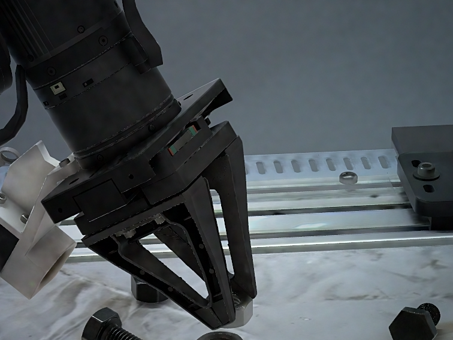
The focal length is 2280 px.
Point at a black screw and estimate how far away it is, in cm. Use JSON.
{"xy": [425, 318], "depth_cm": 118.6}
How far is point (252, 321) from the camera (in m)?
1.227
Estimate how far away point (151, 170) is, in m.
1.056
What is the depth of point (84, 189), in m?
1.071
